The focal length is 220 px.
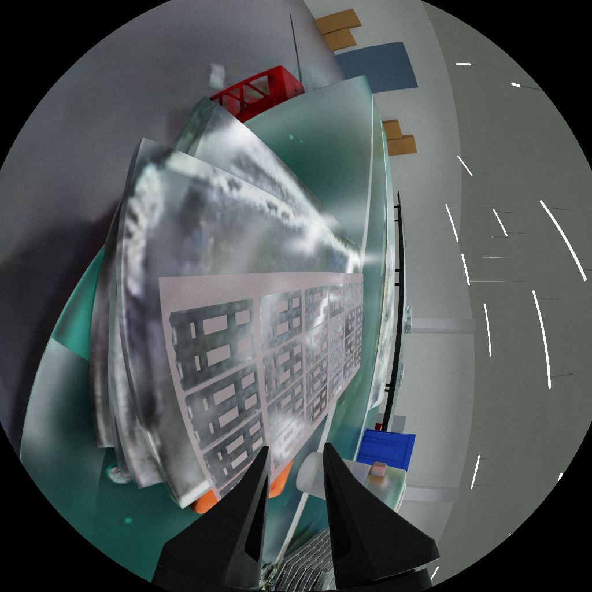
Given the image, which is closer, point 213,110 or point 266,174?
point 213,110

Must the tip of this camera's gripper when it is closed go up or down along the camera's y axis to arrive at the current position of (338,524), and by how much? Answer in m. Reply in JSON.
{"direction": "down", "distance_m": 0.020}

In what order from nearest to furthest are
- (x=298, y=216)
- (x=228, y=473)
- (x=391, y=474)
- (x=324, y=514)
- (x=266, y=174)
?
(x=228, y=473)
(x=266, y=174)
(x=298, y=216)
(x=391, y=474)
(x=324, y=514)

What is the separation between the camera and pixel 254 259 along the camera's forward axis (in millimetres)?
149

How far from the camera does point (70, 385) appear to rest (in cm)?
7.1

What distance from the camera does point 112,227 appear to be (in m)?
0.091

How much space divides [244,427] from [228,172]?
0.551 feet

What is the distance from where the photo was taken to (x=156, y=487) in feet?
0.337

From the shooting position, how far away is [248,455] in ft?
0.414

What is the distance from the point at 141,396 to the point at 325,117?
23.89 inches

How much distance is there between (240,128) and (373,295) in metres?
0.751

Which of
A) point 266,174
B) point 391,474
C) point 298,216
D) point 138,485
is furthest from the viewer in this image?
point 391,474

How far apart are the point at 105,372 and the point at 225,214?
0.119m

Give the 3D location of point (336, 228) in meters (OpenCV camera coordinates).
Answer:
(0.058, -0.097, 0.307)

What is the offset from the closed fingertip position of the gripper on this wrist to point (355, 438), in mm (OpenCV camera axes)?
(216, 434, 570)

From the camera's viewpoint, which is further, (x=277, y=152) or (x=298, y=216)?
(x=277, y=152)

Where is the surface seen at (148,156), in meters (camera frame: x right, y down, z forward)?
(-0.071, -0.067, 0.074)

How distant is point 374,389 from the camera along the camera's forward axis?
828 mm

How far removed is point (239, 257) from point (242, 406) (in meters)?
0.094

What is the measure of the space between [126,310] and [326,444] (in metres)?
0.110

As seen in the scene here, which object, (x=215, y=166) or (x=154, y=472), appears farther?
(x=215, y=166)

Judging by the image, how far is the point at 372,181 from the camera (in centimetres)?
92.9

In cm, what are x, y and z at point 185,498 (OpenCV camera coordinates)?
(-6.8, 12.4, 8.3)

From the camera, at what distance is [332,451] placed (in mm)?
84

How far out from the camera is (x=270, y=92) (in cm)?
70.0

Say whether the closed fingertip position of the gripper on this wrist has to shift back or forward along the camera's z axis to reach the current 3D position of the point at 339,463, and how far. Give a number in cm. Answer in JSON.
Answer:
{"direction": "back", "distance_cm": 2.3}

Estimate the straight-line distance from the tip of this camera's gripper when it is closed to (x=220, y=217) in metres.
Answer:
0.138
